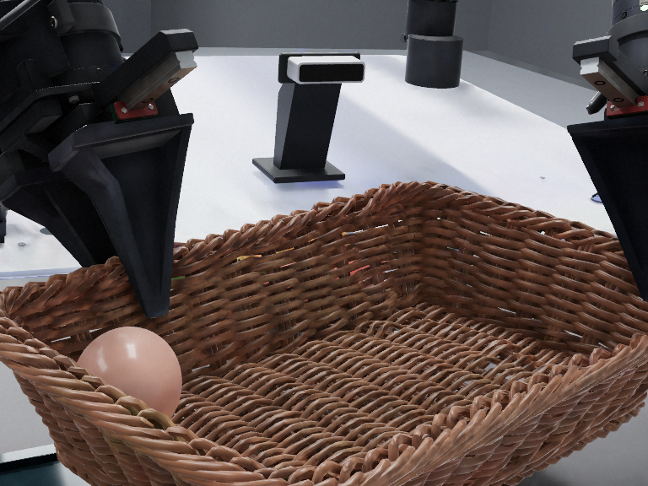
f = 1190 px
Q: Camera distance of point column 556, row 358? Answer in a sentence.
A: The depth of point column 556, row 358 is 55.8 cm.
Q: How far back from the lens is point column 478, row 364? Answer in a sentence.
A: Relative to the camera, point column 478, row 364 sits at a depth of 54.1 cm.
Q: Point column 306, row 329 is how far from the camera? Answer in a sentence.
A: From the viewpoint of this photo, point column 306, row 329 is 56.6 cm away.
Q: Depth reading at point column 74, row 393? Answer in a sentence.
A: The picture puts point column 74, row 393 at a depth of 39.3 cm.
